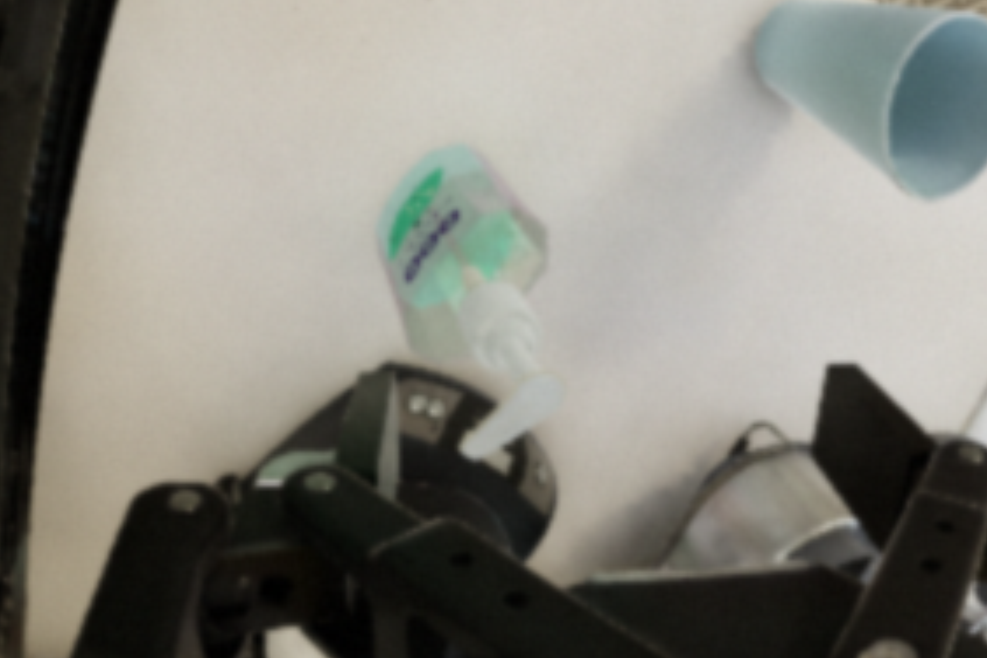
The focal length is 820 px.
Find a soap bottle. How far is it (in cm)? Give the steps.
Location: (477, 229)
Endpoints: (397, 307), (512, 193)
Apparent span = √((512 − 397)² + (307 − 193)²) = 162 px
Physical span ≈ 6.6 cm
Distance from the camera = focal length × physical span / apparent span = 820 × 6.6 / 162 = 33.4 cm
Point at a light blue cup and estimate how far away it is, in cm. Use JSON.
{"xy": [939, 96], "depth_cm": 36.4}
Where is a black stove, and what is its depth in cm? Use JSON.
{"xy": [12, 152], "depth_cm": 32.2}
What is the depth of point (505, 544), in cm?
45.8
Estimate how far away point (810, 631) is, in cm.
8.0
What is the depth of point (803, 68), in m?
0.37
